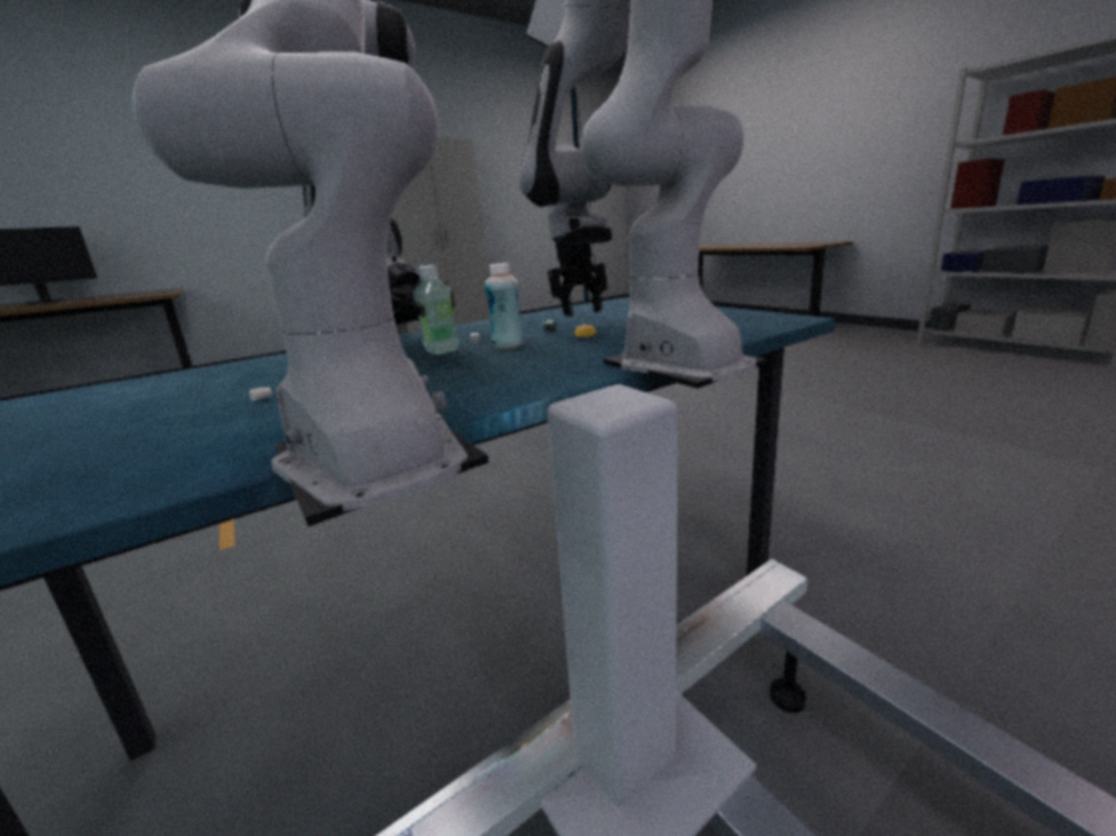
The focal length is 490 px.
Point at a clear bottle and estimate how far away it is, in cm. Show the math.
Location: (436, 325)
Endpoints: (429, 277), (441, 353)
Apparent size = sqrt((441 - 429)^2 + (353 - 277)^2) = 77 px
Real size ≈ 14.0 cm
Depth = focal length * real size / apparent size = 490 * 14.0 / 77 = 89.1 cm
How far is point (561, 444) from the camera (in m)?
0.569
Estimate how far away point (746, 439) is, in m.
2.262
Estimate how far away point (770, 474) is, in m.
1.244
